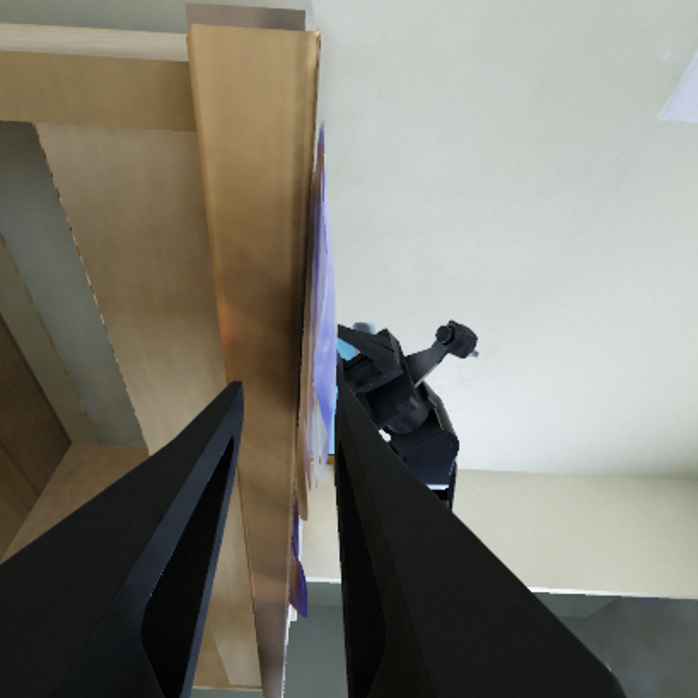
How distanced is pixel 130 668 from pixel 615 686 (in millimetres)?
54

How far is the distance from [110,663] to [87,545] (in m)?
0.013

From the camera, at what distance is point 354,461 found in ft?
0.261

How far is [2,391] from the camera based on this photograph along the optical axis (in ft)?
2.914

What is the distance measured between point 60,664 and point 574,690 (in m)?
0.048

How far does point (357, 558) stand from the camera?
9.3cm

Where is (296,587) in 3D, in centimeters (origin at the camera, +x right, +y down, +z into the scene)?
(-7.8, 27.5, 50.6)

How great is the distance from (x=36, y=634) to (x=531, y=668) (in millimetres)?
49

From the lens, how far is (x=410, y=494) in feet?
0.220

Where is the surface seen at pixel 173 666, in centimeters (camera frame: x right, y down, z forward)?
(-3.6, 5.8, 7.9)

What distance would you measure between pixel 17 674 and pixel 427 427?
1.255 feet

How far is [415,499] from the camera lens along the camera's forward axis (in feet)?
0.217

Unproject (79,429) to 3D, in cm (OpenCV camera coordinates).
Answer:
(-92.3, 23.7, 118.7)

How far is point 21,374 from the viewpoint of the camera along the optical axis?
942mm

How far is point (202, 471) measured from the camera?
7.3 centimetres

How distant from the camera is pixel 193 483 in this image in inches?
2.69

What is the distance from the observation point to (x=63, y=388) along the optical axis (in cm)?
104.2
